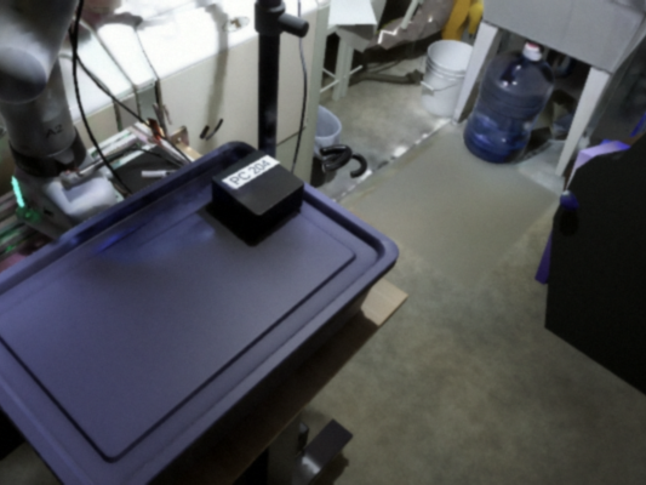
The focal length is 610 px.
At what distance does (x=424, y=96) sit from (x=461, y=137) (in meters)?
0.26

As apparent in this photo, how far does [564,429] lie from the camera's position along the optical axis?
6.082ft

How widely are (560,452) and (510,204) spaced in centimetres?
102.7

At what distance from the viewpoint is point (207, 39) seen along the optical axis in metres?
1.51

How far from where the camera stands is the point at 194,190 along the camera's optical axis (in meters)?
1.06

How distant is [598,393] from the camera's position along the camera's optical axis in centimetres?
194.9

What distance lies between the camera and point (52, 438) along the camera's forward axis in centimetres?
74.5

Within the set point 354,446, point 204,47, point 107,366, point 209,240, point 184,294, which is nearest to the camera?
point 107,366

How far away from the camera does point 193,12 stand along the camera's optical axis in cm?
151.7

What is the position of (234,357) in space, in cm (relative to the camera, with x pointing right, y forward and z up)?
(-12.3, 84.2, -15.9)

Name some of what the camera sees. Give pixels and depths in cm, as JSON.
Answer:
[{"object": "blue water jug", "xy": [498, 102], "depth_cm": 243.1}, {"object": "storage box lid", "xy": [139, 352], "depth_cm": 83.1}, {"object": "small black box", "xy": [238, 187], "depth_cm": 99.4}]

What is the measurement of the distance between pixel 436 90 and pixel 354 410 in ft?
5.01

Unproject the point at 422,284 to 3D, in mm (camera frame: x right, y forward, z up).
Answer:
(350, 2166, -147)

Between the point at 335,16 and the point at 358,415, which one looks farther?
the point at 335,16

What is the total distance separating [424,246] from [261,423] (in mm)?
1449

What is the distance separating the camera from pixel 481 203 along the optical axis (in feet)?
8.11

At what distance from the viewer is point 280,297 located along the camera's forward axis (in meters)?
0.92

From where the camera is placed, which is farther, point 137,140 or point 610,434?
point 610,434
